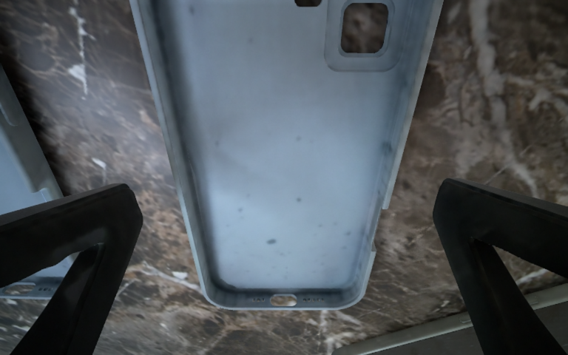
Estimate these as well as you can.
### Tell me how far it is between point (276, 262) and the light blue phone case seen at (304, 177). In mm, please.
Just about 48 mm.

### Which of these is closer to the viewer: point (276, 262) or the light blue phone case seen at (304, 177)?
the light blue phone case seen at (304, 177)

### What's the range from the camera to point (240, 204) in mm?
Approximately 104 mm.

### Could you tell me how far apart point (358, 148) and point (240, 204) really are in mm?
Roughly 49 mm in a straight line.

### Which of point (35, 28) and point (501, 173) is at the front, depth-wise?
Should be point (35, 28).

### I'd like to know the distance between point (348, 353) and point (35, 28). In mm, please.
About 201 mm.

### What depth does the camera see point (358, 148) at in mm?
I'd say 92 mm.

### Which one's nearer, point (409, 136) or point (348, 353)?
That would be point (409, 136).

